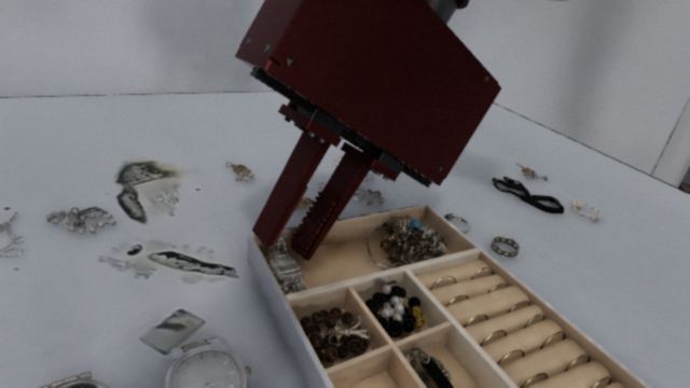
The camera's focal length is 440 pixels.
- the beaded jewelry seen at (395, 321) distance from viewpoint: 25.2 cm
- lens-to-black hair tie seen at (546, 208) distance: 43.1 cm
- closer one (the point at (193, 272), the dark beaded bracelets seen at (329, 319)): the dark beaded bracelets seen at (329, 319)
